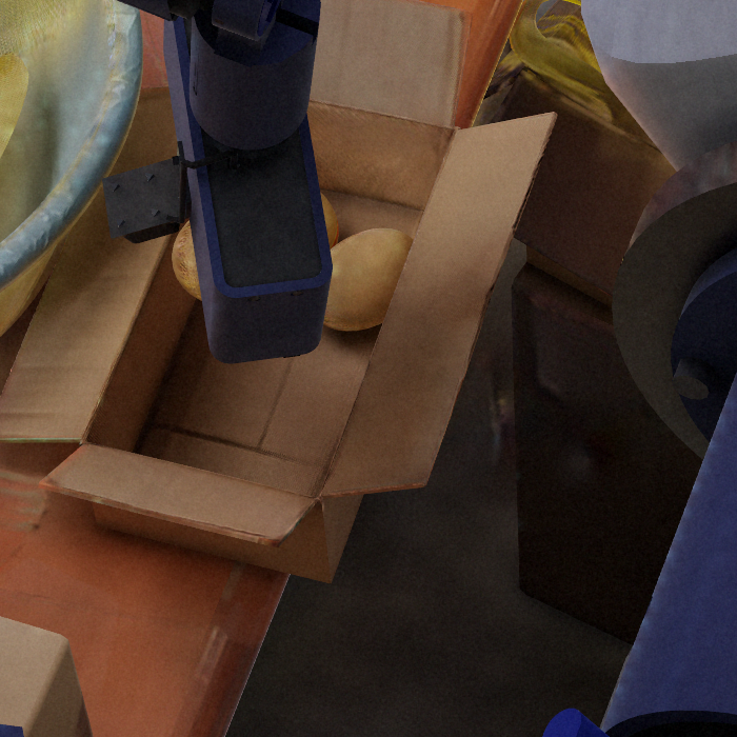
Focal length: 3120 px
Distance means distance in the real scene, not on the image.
- Q: distance between the point at column 6, row 132 and the point at column 723, row 578?
- 2.7 ft
- Q: distance between the point at column 518, row 458 and the point at column 334, row 39?
- 2.1 ft
- Q: distance between the point at column 697, row 199 and the point at column 313, row 338?
- 1.7 ft
- farther from camera: the point at column 6, row 132 or the point at column 723, row 578?
- the point at column 6, row 132
- Order the point at column 313, row 338 and the point at column 697, row 199 by distance to the camera: which is closest?
- the point at column 697, row 199
